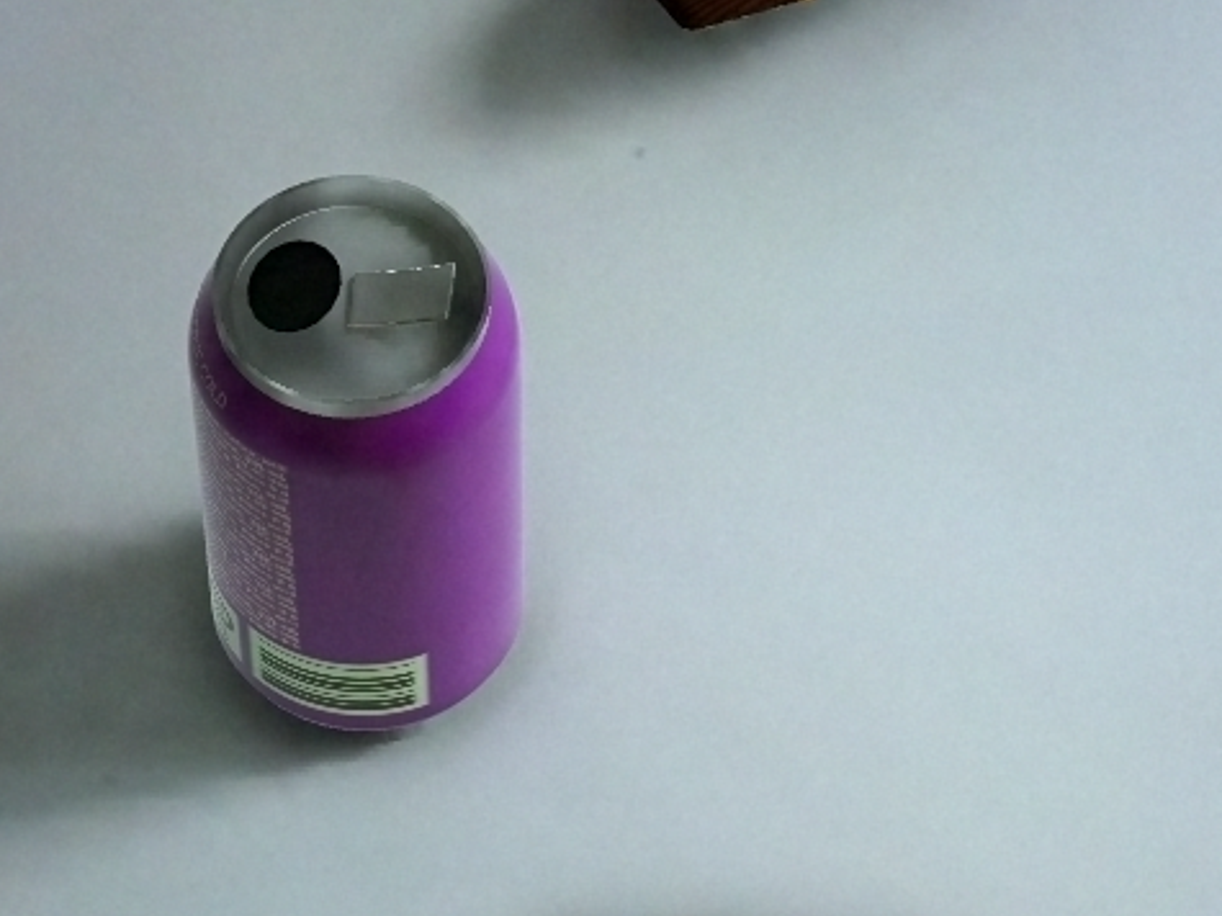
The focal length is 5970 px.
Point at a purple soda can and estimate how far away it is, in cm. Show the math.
Position in the image: (400, 613)
Opposite edges: (198, 455), (521, 449)
Size in pixels = sqrt((521 - 198)^2 + (455 - 449)^2) = 323 px
Actual size: about 6.4 cm
Distance = focal length * actual size / size in pixels = 5970 * 6.4 / 323 = 118.3 cm
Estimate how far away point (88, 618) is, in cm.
126.5
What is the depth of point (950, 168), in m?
1.34
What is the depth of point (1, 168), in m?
1.33
